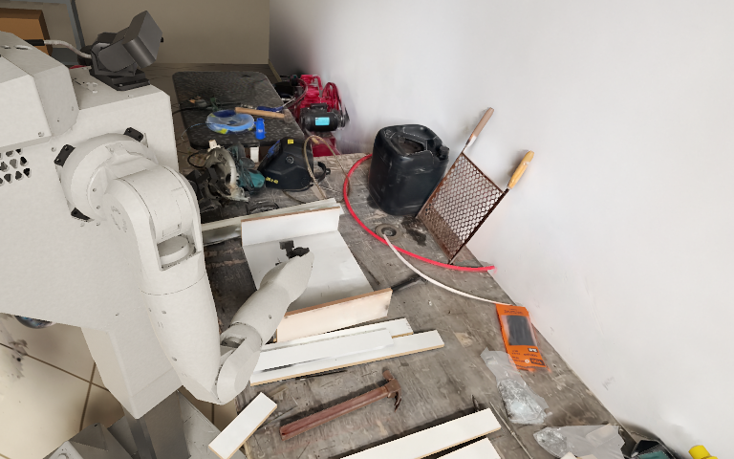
Could you estimate how far the long white strip @ [451, 438] is from the camera? Round it. Reply in plain English. Answer: From the viewpoint of this photo, the long white strip @ [451, 438] is 122 cm away.
Camera-to-rusty barbecue grill @ [517, 172] range? Round it. Reply in plain English. Answer: The z-distance from the camera to the rusty barbecue grill @ [517, 172] is 159 cm.
distance camera the spot at [336, 357]
Round it. Reply in plain English. Answer: The estimated depth of the spot at [336, 357] from the camera is 138 cm.
Find the real distance, not the image one, between the clear plastic bag @ [585, 443] and the rusty barbecue grill @ [517, 172]. Round it. Reply in plain English. Answer: The rusty barbecue grill @ [517, 172] lies at a distance from the clear plastic bag @ [585, 443] of about 89 cm.
Which lies at the greater depth: the black welding helmet @ [288, 156] or the clear plastic bag @ [585, 443]? Reply in plain English. Answer: Seen from the camera, of the black welding helmet @ [288, 156] and the clear plastic bag @ [585, 443] the further one is the black welding helmet.
How much distance separates the camera from the circular saw @ [232, 183]? Round it. Reply in plain English. Answer: The distance from the camera to the circular saw @ [232, 183] is 181 cm.
What's the range from the camera to the black jerrycan @ [404, 180]? Round it. Reply in plain English. Answer: From where the picture was taken, the black jerrycan @ [404, 180] is about 189 cm away.
Compare the spot at [146, 327] with the spot at [506, 423]: which one is closer to the camera? Reply in plain English. Answer: Of the two, the spot at [146, 327] and the spot at [506, 423], the one nearest the camera is the spot at [146, 327].
